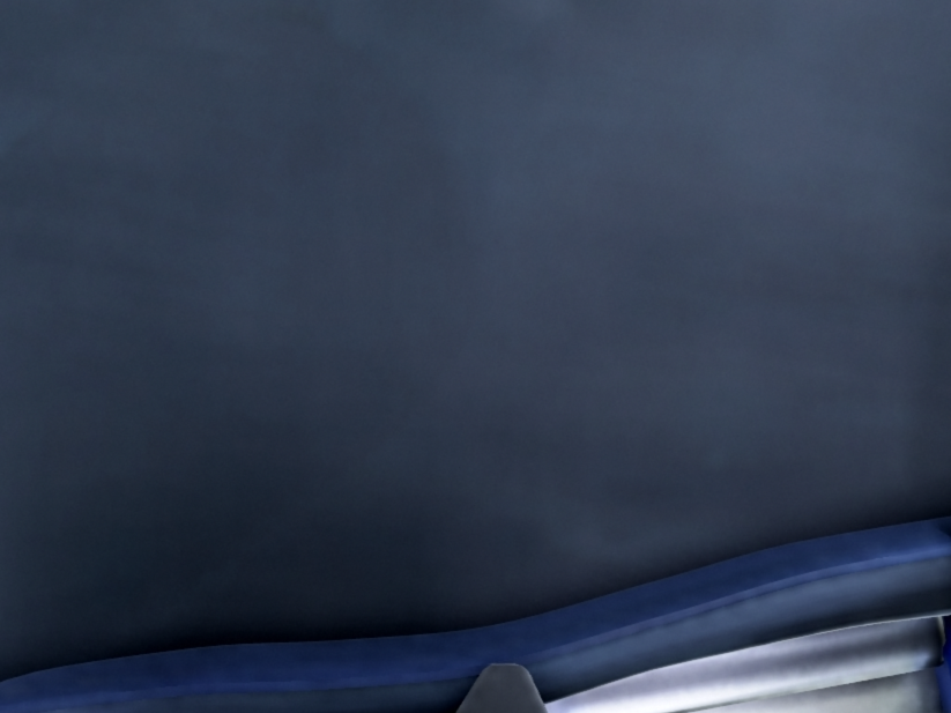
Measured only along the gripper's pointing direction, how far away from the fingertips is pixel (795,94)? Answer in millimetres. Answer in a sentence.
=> The remaining forward travel before the fingers are even with pixel (795,94) is 39 mm.
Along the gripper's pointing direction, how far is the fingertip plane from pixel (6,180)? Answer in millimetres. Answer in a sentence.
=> The fingertips would draw even with pixel (6,180) after a forward move of 33 mm.
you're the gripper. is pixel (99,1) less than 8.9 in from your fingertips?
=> Yes
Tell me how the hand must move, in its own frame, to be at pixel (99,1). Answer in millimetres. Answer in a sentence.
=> In the end effector's own frame, reaching pixel (99,1) takes a move of 49 mm to the left, 71 mm up and 41 mm forward.
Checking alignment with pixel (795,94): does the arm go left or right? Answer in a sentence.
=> From the hand's current position, pixel (795,94) is to the right.
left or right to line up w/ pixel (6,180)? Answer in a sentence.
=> The side of the gripper that pixel (6,180) is on is the left.
